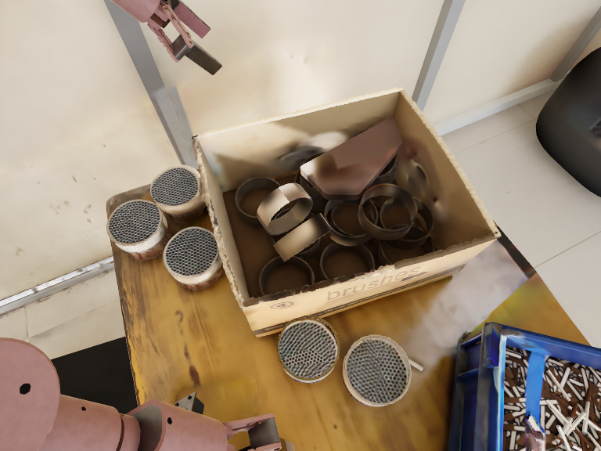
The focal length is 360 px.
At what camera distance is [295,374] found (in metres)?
0.444

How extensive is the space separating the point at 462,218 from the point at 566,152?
1.382 meters

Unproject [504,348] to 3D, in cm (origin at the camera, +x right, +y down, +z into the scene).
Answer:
(22.9, 13.8, 39.9)

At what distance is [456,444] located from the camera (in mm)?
446

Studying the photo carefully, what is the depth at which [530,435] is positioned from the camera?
387mm

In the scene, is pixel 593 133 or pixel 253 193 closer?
pixel 253 193

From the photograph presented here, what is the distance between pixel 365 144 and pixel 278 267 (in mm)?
240

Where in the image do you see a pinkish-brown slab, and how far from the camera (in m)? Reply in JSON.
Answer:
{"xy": [363, 163], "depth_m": 0.556}

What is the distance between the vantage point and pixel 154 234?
546 millimetres

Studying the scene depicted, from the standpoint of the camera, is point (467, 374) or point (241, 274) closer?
point (467, 374)

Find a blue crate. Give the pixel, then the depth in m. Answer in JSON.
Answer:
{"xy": [475, 390], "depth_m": 0.440}

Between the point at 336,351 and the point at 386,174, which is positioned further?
the point at 386,174

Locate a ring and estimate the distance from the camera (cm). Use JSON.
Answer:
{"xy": [320, 226], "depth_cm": 47.8}

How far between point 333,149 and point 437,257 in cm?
24.0

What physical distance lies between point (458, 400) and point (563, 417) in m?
0.114

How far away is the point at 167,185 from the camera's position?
588 mm

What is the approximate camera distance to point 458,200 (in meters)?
0.490

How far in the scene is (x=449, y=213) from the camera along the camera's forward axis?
1.712ft

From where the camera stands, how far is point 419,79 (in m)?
1.372

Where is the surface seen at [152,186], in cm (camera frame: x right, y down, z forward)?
(-24.5, -6.4, 58.8)
